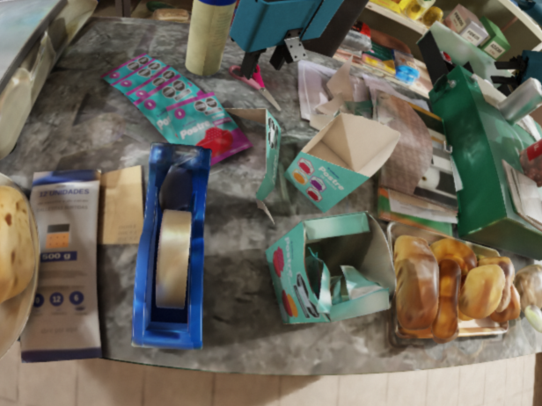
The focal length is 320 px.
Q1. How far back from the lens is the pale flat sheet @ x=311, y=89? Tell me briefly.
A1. About 0.553 m from the camera.

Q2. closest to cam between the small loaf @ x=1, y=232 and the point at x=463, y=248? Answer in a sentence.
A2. It's the small loaf @ x=1, y=232.

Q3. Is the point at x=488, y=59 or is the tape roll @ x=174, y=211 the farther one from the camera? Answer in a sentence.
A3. That would be the point at x=488, y=59.

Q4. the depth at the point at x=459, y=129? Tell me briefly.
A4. 0.556 m, roughly.

